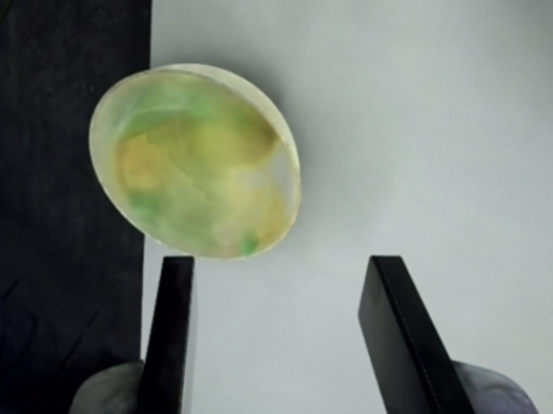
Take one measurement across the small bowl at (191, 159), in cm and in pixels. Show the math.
Real span ≈ 8.0 cm
Opposite edges: (92, 162), (298, 162)
Span in pixels = 298 − 92 = 206 px
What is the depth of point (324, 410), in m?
0.28
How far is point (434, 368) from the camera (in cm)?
7.7
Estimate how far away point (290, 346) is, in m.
0.25
